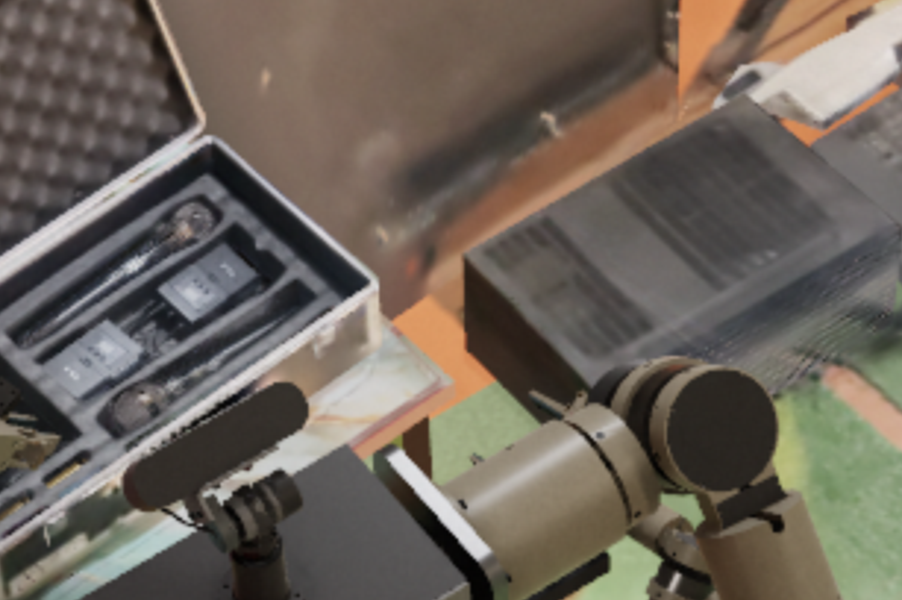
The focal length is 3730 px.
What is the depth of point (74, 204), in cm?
382.2
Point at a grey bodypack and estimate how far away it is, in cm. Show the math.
Position in the image: (110, 363)
Endpoints: (64, 385), (129, 338)
Apparent size = sqrt((129 - 64)^2 + (385 - 338)^2) = 80 px
True size ≈ 8.5 cm
Depth = focal length * true size / apparent size = 3730 * 8.5 / 80 = 396.3 cm
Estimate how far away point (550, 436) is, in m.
3.157
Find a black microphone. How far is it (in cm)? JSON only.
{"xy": [163, 245], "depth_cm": 385.1}
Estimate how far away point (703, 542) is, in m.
3.150
